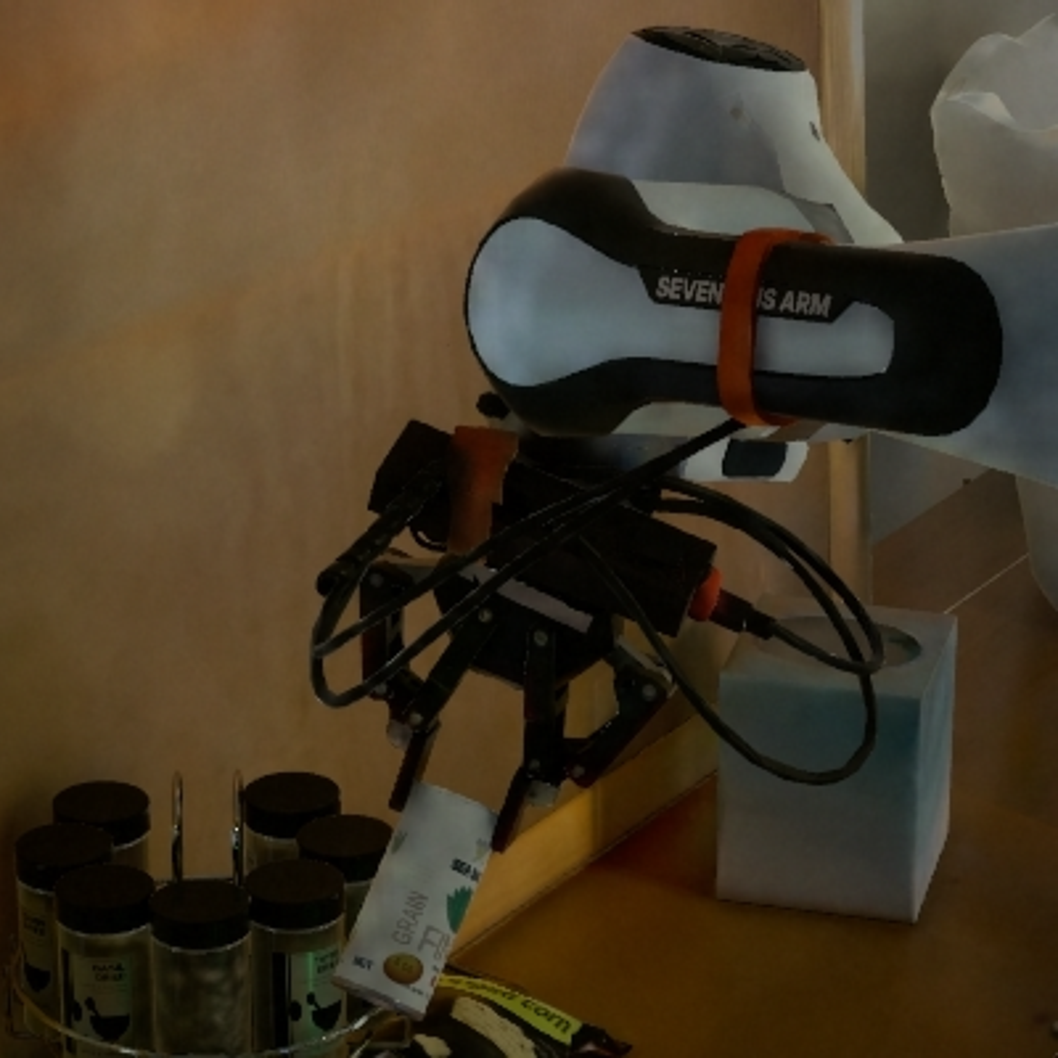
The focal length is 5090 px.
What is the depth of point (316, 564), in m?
2.486
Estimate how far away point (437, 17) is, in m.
2.493
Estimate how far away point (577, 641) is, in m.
2.069
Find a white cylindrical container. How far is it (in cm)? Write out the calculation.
Position in the image: (453, 853)
Edges: (374, 1004), (460, 796)
Apparent size = sqrt((460 - 374)^2 + (1004 - 796)^2) = 225 px
Real size: about 9.3 cm
Depth = focal length * real size / apparent size = 5090 * 9.3 / 225 = 210.4 cm
